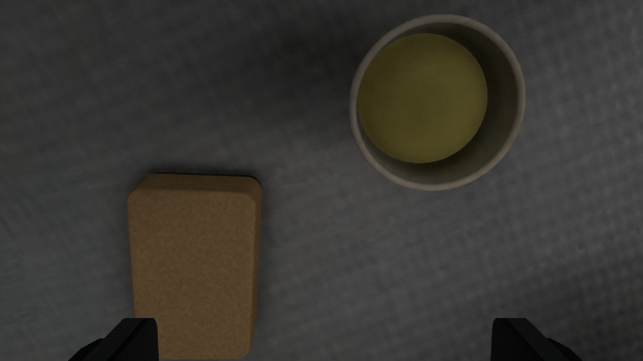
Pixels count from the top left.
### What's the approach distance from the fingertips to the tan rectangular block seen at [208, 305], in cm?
13.9 cm

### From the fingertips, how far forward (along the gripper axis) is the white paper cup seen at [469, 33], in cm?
8.1 cm

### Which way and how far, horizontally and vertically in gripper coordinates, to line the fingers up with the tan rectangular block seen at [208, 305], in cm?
6.6 cm to the left; 4.8 cm down

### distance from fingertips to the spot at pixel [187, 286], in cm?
16.2 cm

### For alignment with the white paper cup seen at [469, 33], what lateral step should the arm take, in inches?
2.4 in to the right

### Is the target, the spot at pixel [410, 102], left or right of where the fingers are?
right

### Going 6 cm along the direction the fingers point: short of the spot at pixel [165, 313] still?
yes

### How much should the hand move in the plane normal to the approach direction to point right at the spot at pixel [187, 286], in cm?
7.7 cm to the left; 3.6 cm down

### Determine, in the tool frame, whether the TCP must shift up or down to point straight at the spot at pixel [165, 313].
down

